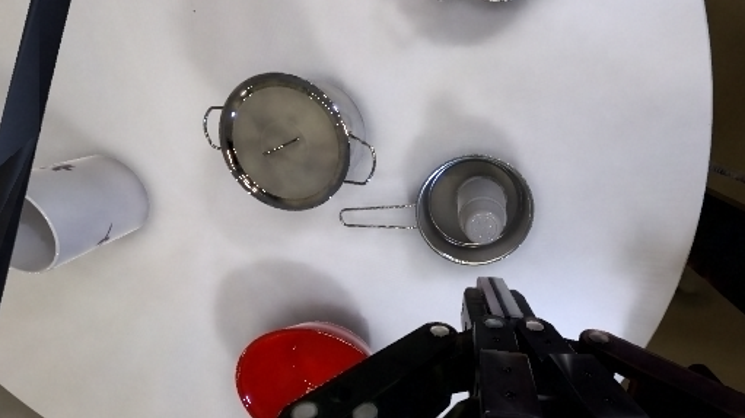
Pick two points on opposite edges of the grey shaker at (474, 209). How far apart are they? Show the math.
Real size: about 3.6 cm
Opposite edges: (457, 209), (505, 209)
Apparent size = 505 - 457 = 48 px
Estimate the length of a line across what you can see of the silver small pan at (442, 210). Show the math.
Real size: about 8.3 cm
Opposite edges: (424, 181), (463, 264)
Apparent size = sqrt((463 - 424)^2 + (264 - 181)^2) = 92 px
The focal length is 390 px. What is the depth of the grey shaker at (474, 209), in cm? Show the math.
Distance from the camera = focal length * real size / apparent size = 390 * 3.6 / 48 = 29.2 cm
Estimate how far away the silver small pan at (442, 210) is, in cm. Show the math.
Distance from the camera = focal length * real size / apparent size = 390 * 8.3 / 92 = 35.2 cm
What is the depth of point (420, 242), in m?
0.373
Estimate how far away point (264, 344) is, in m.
0.389
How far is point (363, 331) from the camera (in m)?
0.423
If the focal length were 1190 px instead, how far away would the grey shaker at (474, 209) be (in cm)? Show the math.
Distance from the camera = focal length * real size / apparent size = 1190 * 3.6 / 48 = 89.2 cm
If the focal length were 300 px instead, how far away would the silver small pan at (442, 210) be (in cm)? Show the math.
Distance from the camera = focal length * real size / apparent size = 300 * 8.3 / 92 = 27.1 cm
